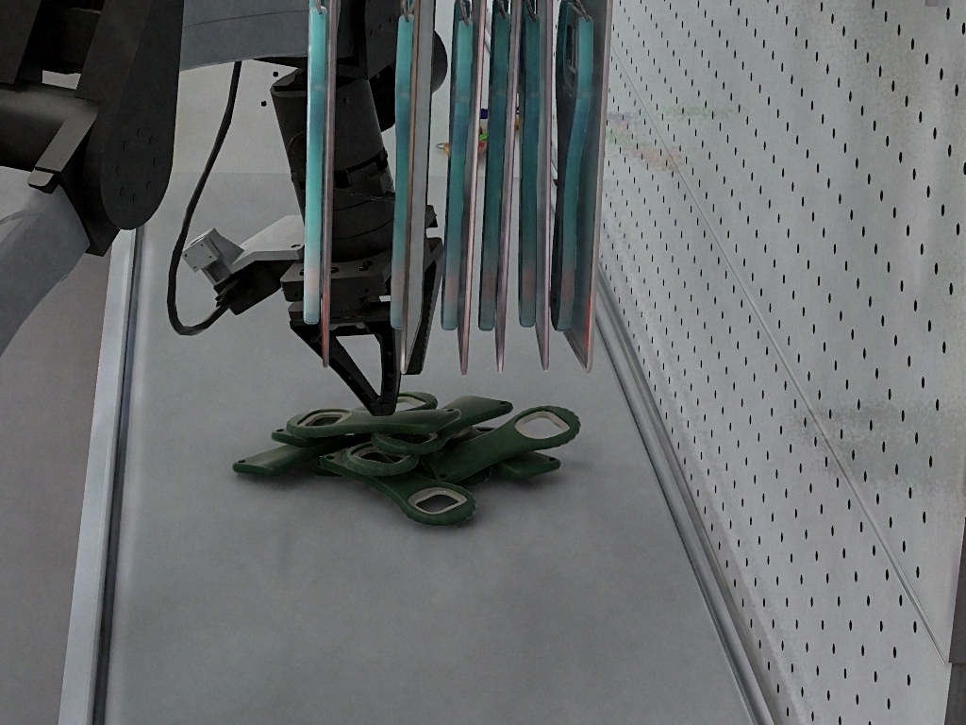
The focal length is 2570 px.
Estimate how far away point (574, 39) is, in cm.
106.5
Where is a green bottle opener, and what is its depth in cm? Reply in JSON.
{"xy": [415, 419], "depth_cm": 156.0}
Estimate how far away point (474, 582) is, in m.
1.447
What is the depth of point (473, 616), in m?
1.407
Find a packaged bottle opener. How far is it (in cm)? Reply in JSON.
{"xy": [319, 59], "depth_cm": 100.2}
